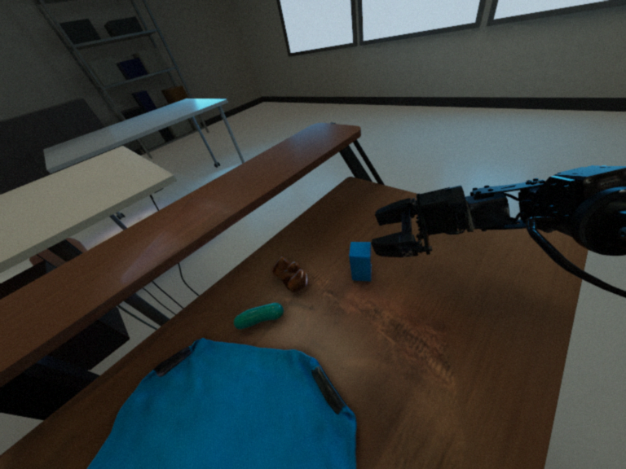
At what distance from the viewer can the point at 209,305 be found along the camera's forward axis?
391mm

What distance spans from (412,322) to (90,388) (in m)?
0.462

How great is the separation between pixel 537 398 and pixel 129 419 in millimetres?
459

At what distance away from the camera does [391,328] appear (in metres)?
0.306

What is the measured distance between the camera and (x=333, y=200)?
0.544 m

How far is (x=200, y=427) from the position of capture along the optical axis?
0.865ft

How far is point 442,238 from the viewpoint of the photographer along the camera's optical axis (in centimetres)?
40.0

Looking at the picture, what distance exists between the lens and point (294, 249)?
45.0cm

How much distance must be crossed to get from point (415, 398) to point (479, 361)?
0.086 m

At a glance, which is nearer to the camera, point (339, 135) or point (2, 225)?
point (339, 135)

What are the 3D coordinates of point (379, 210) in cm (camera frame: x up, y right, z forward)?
(3.5, 9.6, 32.9)

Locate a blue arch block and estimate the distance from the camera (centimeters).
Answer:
[359, 265], 34.1 centimeters

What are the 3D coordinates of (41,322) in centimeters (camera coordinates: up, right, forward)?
(-9.8, -30.4, 25.6)

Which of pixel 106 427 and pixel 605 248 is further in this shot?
pixel 106 427

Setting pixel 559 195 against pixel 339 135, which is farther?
pixel 339 135

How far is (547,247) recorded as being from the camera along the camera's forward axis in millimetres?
166

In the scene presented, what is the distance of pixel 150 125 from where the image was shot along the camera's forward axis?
1644 mm

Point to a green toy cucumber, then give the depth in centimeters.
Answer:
(273,312), 33.2 centimeters

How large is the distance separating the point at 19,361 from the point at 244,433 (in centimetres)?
23.5
